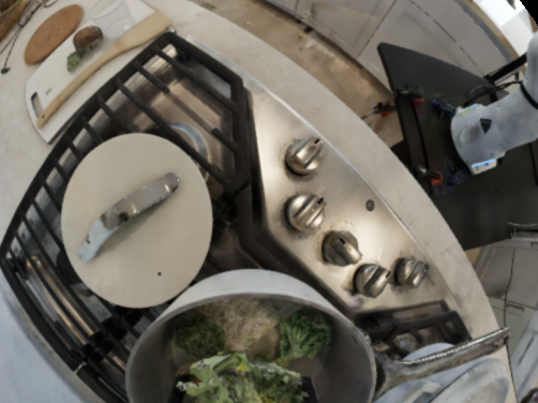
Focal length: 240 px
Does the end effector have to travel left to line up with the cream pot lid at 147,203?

yes

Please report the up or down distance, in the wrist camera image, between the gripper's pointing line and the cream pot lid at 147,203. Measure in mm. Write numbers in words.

up by seventy-seven millimetres

